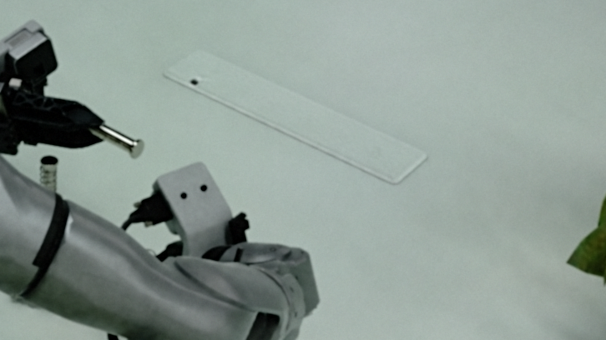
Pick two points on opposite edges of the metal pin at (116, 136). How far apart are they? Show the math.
Physical size ≈ 4.2 cm
Edges: (99, 126), (142, 152)
Size in pixels = √((142 − 99)² + (152 − 126)²) = 50 px
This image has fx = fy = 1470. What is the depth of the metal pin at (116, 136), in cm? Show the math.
Depth = focal length × physical size ÷ size in pixels = 1470 × 4.2 ÷ 50 = 123.5 cm
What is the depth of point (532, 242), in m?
1.377
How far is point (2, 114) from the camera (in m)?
1.207
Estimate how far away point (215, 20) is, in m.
1.659
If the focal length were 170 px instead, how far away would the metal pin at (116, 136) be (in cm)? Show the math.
Depth = focal length × physical size ÷ size in pixels = 170 × 4.2 ÷ 50 = 14.3 cm
